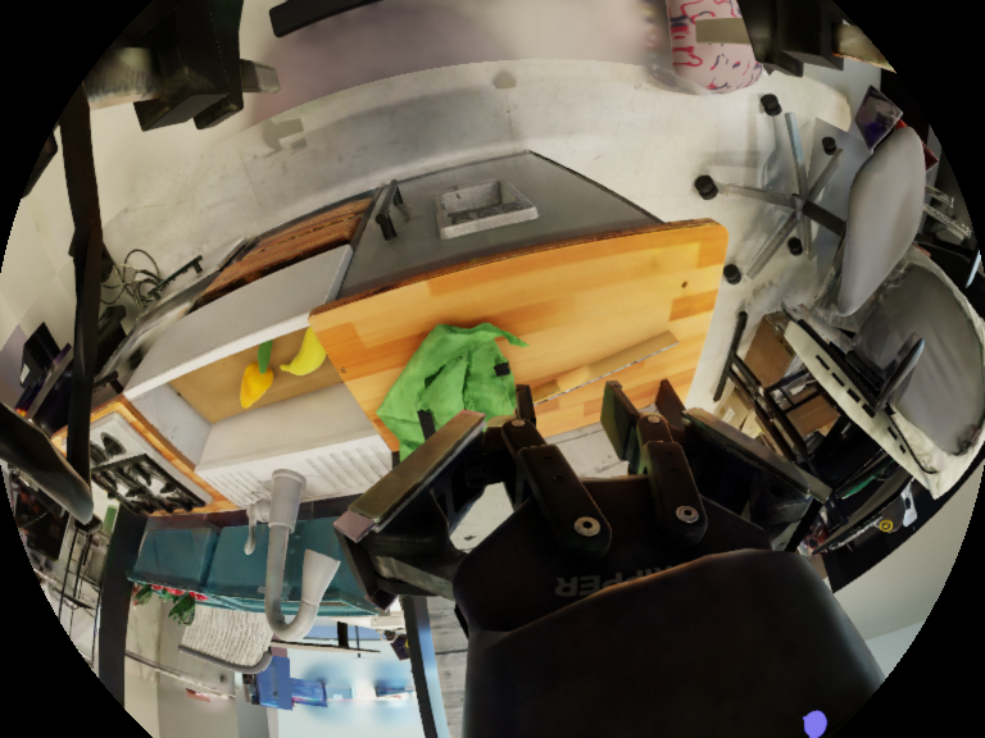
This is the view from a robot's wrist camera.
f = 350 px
**Can you tell how far the white sink @ (285,456) is from the camera? Answer in a sentence.**
From where the picture was taken, the white sink @ (285,456) is about 366 mm away.

**Should the hand be moved left or right to match up with pixel (470,342)? Answer in a sentence.**
To line up with pixel (470,342), the gripper must shift left.

**how far left or right do the fingers have to go to be in line with the white sink @ (285,456)
Answer in a sentence.**
The left-right offset of the white sink @ (285,456) with respect to the end effector is 298 mm to the left.

